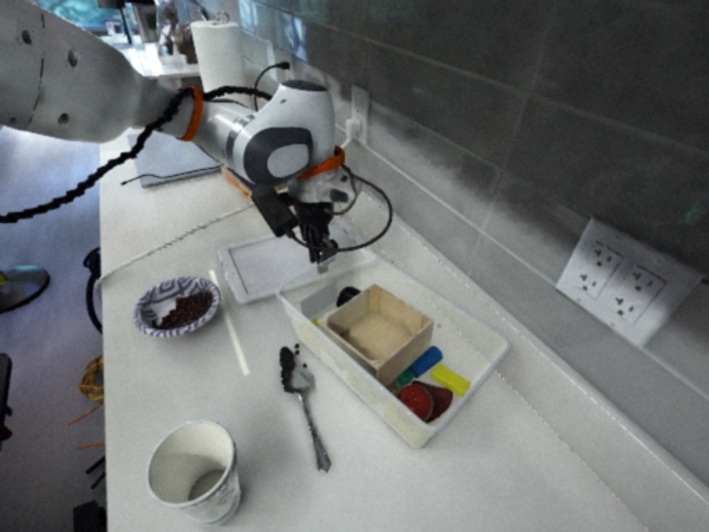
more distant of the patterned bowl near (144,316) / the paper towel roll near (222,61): The paper towel roll
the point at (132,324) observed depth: 0.679 metres
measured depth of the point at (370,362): 0.510 metres
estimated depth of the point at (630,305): 0.407 metres
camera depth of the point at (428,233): 0.720 metres
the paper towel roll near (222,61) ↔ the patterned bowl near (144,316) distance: 1.147 metres
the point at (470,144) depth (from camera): 0.558 metres
